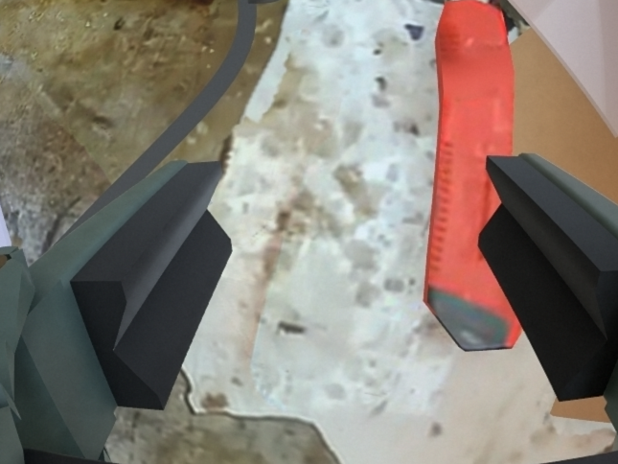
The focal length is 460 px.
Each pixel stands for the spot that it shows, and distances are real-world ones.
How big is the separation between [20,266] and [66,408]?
0.059 ft

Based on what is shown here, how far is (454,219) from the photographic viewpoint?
159 mm

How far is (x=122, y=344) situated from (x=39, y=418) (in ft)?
0.05

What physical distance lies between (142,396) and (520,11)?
0.674ft

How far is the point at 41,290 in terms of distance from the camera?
47 mm

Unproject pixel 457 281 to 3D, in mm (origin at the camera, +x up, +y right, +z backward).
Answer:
(-17, 53, -156)

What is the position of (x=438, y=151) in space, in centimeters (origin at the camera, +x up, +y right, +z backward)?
(3.1, 4.9, -16.8)

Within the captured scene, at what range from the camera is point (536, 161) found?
0.271 ft

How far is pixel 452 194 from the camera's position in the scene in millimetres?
160

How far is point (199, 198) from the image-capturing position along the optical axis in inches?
3.17

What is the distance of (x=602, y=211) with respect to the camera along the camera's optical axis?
5.9cm

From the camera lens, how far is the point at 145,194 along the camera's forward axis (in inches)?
2.98

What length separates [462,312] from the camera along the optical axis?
154mm

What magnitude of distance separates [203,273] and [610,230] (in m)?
0.07

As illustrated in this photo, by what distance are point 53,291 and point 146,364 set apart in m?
0.02

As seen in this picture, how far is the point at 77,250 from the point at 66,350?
0.55 inches

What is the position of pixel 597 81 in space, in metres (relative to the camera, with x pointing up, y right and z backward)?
(0.069, 0.127, -0.168)

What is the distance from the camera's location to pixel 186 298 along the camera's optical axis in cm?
7.6
